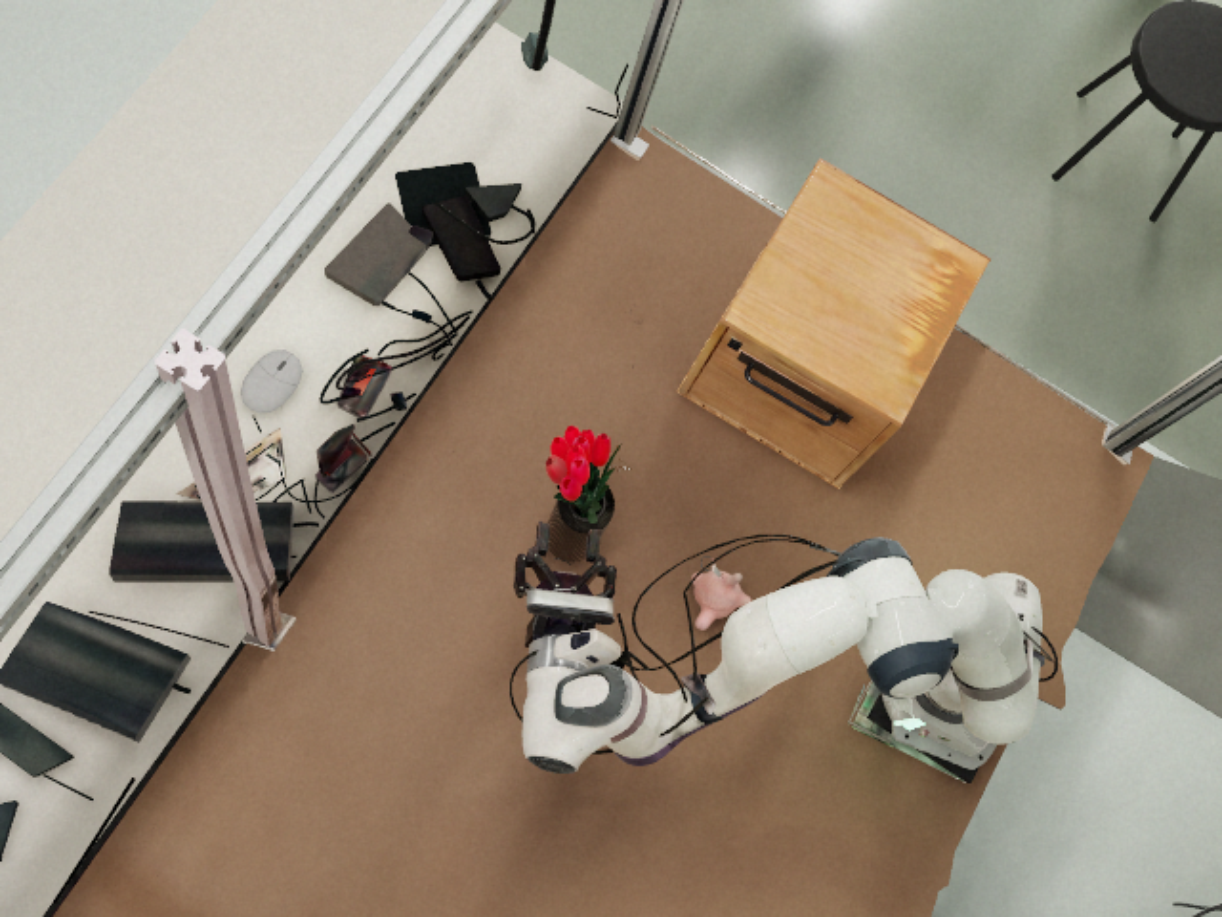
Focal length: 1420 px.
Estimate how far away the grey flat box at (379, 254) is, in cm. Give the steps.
Actual size ≈ 11.4 cm
Endpoints: (356, 235), (404, 276)
Apparent size = sqrt((404 - 356)^2 + (276 - 235)^2) = 63 px
Depth = focal length * actual size / apparent size = 1420 * 11.4 / 63 = 257.0 cm
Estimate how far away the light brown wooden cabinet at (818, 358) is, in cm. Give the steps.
Actual size ≈ 47.3 cm
Endpoints: (767, 444), (907, 210)
Apparent size = sqrt((907 - 767)^2 + (444 - 210)^2) = 273 px
Depth = focal length * actual size / apparent size = 1420 * 47.3 / 273 = 246.0 cm
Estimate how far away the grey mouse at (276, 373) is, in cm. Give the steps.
Actual size ≈ 12.3 cm
Endpoints: (249, 408), (293, 353)
Apparent size = sqrt((293 - 249)^2 + (408 - 353)^2) = 70 px
Depth = focal length * actual size / apparent size = 1420 * 12.3 / 70 = 249.5 cm
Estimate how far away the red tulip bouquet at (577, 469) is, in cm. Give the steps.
Actual size ≈ 11.7 cm
Endpoints: (567, 502), (591, 430)
Apparent size = sqrt((591 - 567)^2 + (502 - 430)^2) = 76 px
Depth = focal length * actual size / apparent size = 1420 * 11.7 / 76 = 218.6 cm
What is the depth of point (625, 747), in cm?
192.6
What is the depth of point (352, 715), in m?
2.28
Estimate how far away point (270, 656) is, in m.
2.29
